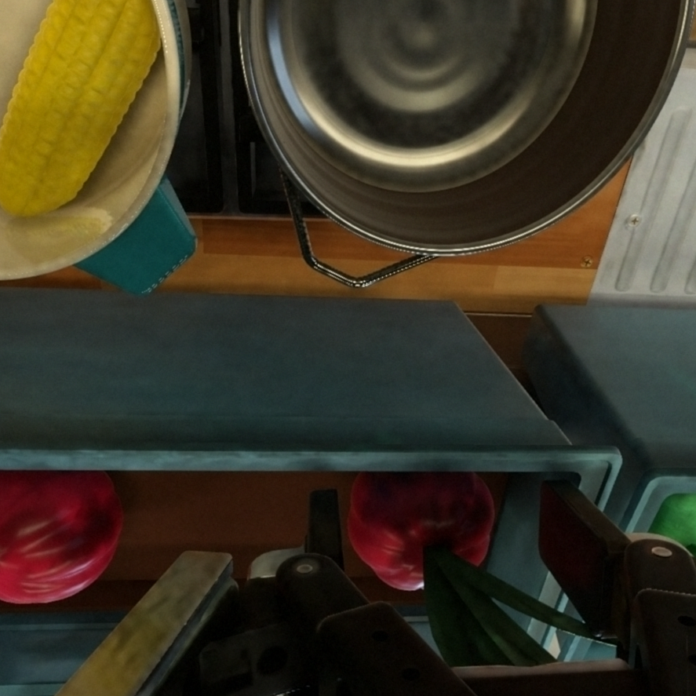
Is it the surface at <505, 231> or the yellow toy corn located at <118, 23> that's closer to the gripper fingers?
A: the surface at <505, 231>
B: the yellow toy corn located at <118, 23>
A

Lateral shift needed to align the end effector with the surface at <303, 92>?
A: left 0.035 meters
B: right 0.035 meters
A

What's the sideways correction so the jaws line up with the surface at <387, 151>? I need it in meters.
left 0.004 meters

From the camera, how far is the surface at <303, 92>?
A: 0.232 meters
B: 0.774 meters
C: 0.424 meters
D: 1.413 meters
A

For the gripper to line up with the surface at <303, 92>, what vertical move in the tool frame is needed?
A: up 0.118 meters
B: down 0.118 meters
A

Report the depth value at the surface at <387, 151>.
A: 0.246 meters
B: 0.540 meters
A

